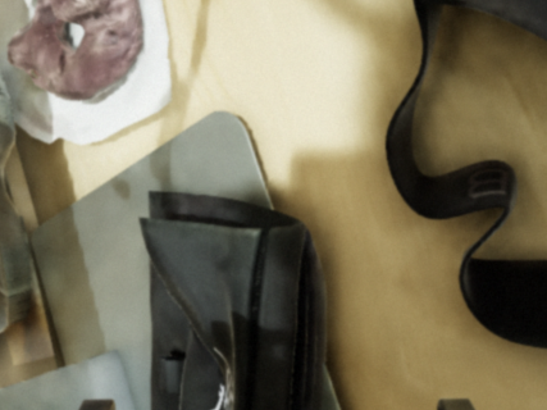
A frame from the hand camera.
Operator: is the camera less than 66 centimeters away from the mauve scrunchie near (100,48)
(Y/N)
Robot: Y
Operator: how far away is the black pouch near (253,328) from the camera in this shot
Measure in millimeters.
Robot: about 246 millimeters
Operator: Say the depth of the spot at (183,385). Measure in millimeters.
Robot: about 297 millimeters
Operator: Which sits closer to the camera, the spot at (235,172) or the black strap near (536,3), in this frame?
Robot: the black strap near (536,3)
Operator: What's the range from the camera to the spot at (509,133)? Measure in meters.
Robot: about 0.210 meters
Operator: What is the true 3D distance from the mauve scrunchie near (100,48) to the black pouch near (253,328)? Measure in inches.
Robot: about 6.5 inches
